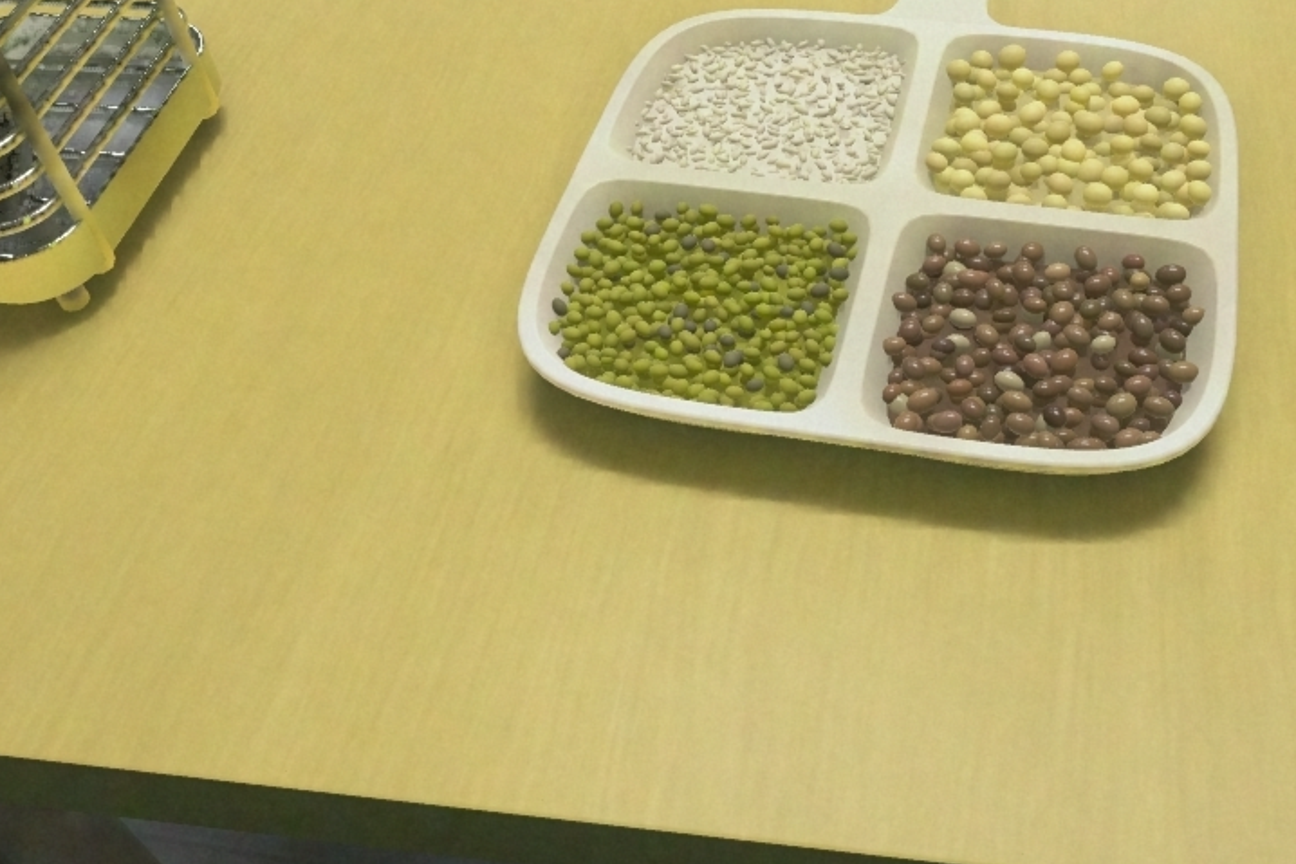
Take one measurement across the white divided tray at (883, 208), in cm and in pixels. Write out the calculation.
Actual size: about 16.1 cm
Opposite edges: (590, 140), (1238, 232)
Size in the image = sqrt((1238 - 590)^2 + (232 - 140)^2) = 654 px
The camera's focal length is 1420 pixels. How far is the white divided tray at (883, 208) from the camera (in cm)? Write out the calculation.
Depth = focal length * actual size / size in the image = 1420 * 16.1 / 654 = 35.0 cm
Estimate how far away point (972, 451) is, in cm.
29.1
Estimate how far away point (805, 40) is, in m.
0.400
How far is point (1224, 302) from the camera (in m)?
0.316
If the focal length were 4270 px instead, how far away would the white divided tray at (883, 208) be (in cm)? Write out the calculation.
Depth = focal length * actual size / size in the image = 4270 * 16.1 / 654 = 105.1 cm
